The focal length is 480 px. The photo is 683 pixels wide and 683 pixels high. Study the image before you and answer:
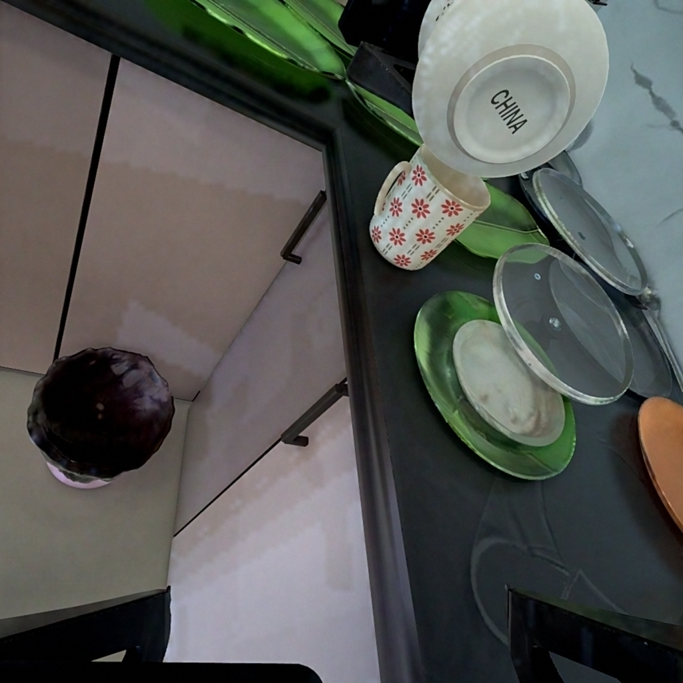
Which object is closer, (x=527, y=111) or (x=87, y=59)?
(x=527, y=111)

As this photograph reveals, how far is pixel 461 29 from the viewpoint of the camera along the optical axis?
0.172 metres

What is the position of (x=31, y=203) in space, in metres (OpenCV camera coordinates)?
(-0.422, -0.188, 0.656)

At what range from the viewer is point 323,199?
634 millimetres

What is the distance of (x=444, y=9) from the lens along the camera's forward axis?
7.82 inches

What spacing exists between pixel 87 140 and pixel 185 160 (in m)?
0.115

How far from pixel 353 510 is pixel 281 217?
440 millimetres

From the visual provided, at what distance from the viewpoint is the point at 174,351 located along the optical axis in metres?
0.967

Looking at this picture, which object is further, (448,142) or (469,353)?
(469,353)

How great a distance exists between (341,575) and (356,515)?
0.182 feet

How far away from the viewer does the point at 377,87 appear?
25.1cm

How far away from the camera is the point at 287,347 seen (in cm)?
69.2

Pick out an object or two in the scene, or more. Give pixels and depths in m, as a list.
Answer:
- green leaf platter [257, 21]: 0.609 m
- white cup [542, 64]: 0.170 m
- glass lid [569, 331]: 0.528 m
- tall red flower mug [424, 187]: 0.414 m

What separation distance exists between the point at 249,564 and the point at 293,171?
519 mm

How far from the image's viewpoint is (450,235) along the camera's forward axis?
17.48 inches

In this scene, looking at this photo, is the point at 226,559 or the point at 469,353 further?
the point at 226,559

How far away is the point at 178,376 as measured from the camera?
1.046m

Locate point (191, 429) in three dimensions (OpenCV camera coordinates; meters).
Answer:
(-0.339, 0.198, 1.088)
